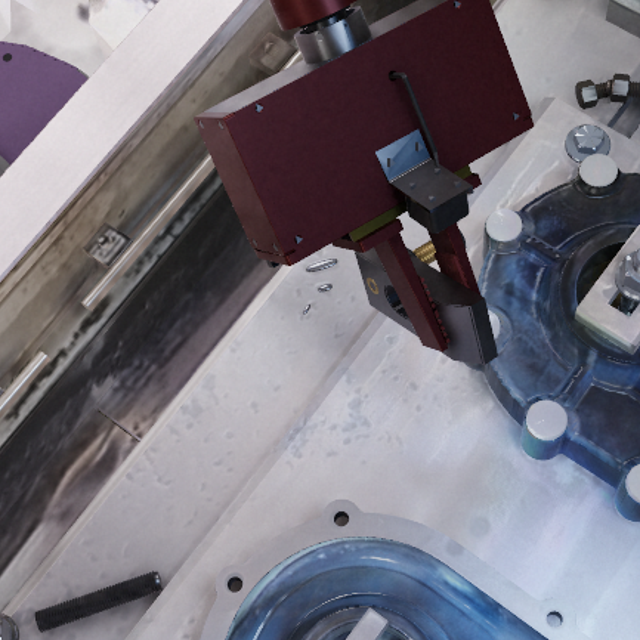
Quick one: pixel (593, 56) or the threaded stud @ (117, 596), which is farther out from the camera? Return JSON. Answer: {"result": "pixel (593, 56)"}
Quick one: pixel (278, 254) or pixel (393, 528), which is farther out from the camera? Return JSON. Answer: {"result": "pixel (393, 528)"}
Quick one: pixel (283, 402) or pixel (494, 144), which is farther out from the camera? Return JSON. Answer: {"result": "pixel (283, 402)"}
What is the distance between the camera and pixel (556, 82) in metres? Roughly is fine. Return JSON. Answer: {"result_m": 1.00}
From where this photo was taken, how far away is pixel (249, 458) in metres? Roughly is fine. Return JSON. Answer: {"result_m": 0.91}
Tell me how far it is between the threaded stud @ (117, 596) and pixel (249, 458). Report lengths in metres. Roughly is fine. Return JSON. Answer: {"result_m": 0.13}
